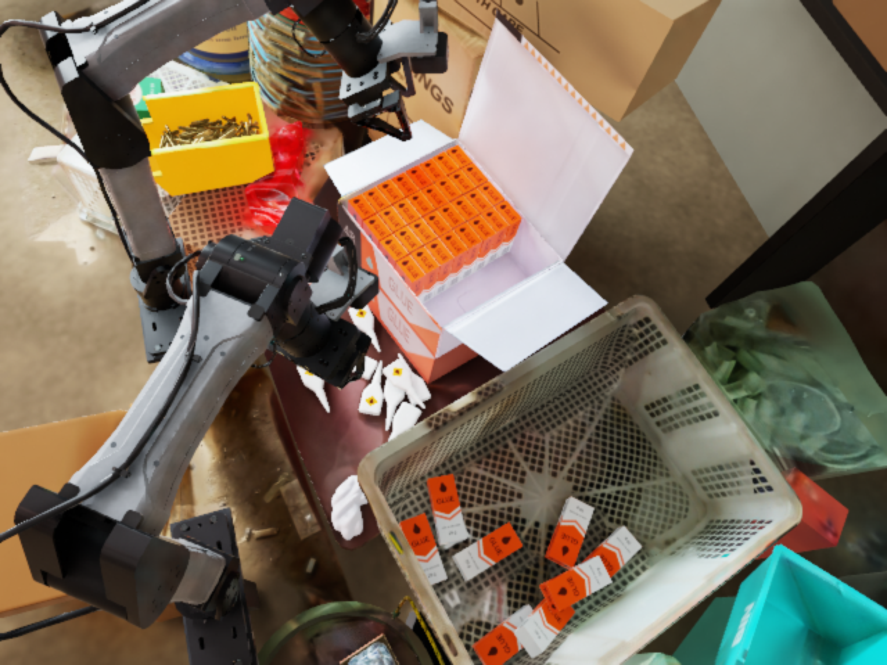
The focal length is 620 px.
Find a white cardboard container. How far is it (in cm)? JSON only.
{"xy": [532, 161], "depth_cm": 83.1}
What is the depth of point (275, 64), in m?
1.17
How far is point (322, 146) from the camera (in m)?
1.28
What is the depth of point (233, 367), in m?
0.49
